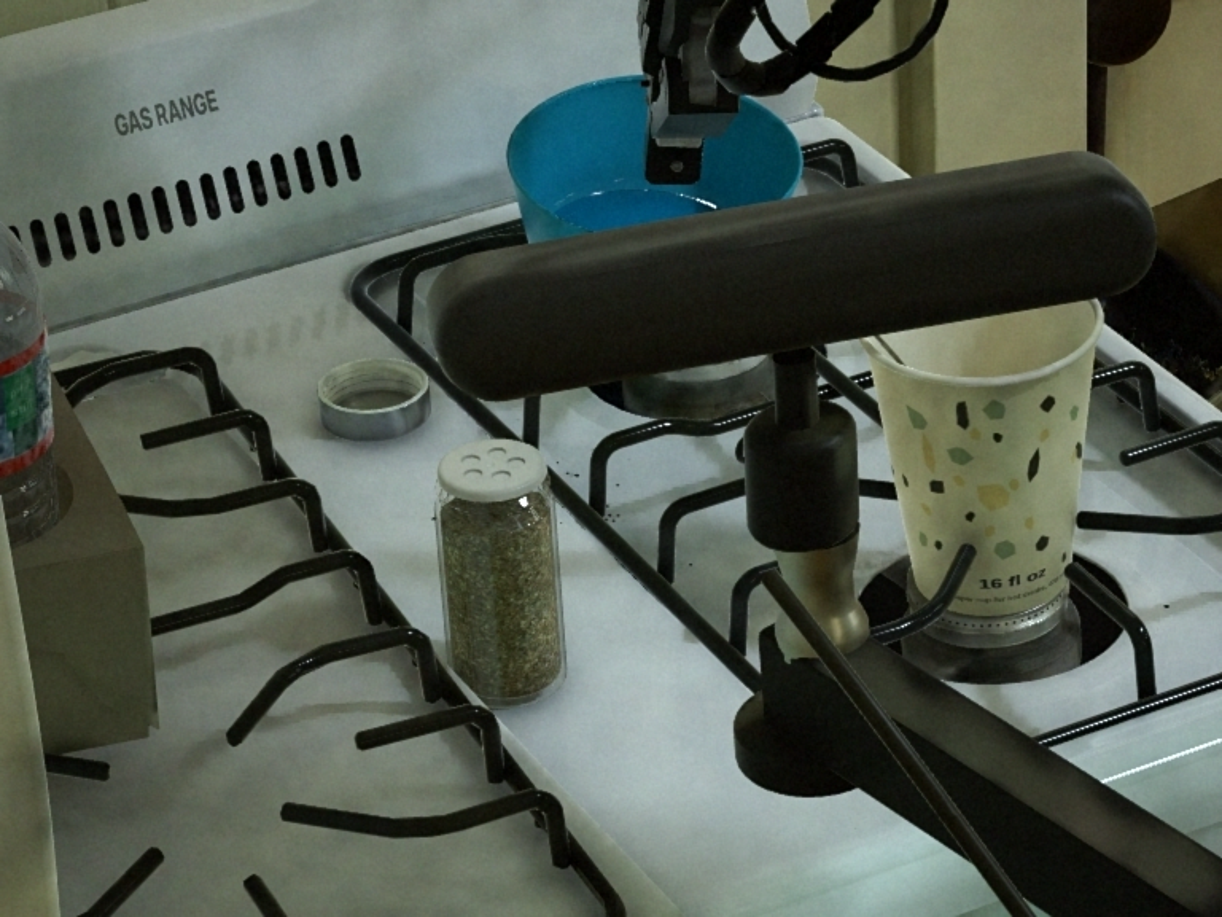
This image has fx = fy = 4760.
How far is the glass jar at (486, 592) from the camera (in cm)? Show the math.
Real size ≈ 4.3 cm
Edges: (441, 596), (561, 587)
Size in pixels = √((561 - 441)² + (596 - 587)²) = 120 px
Distance from the camera = focal length × real size / size in pixels = 4760 × 4.3 / 120 = 170.6 cm
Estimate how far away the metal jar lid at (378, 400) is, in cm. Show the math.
Real size ≈ 4.5 cm
Edges: (318, 400), (431, 400)
Size in pixels = 431 - 318 = 113 px
Distance from the camera = focal length × real size / size in pixels = 4760 × 4.5 / 113 = 189.6 cm
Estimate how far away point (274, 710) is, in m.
1.690
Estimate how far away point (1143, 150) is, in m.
2.519
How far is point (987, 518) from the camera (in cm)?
173.2
